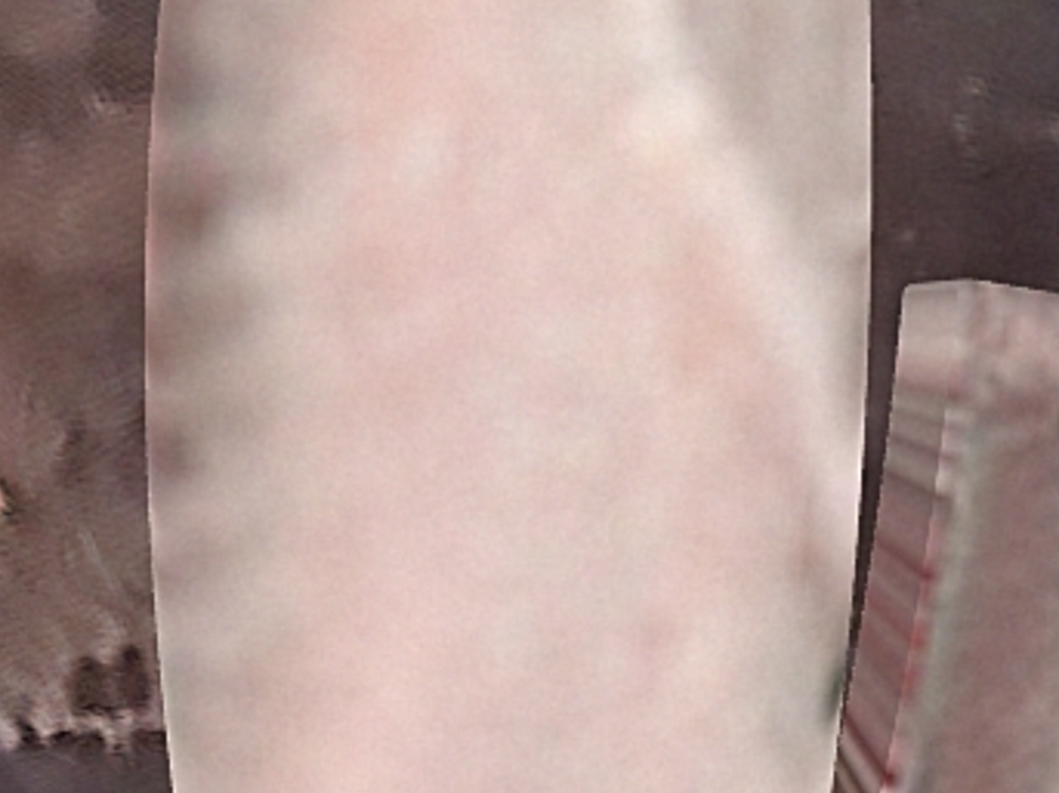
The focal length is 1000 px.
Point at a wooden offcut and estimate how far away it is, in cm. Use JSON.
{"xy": [436, 177], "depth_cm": 6.2}
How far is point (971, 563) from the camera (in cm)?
14.8
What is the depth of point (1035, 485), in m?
0.145
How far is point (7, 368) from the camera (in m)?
0.176
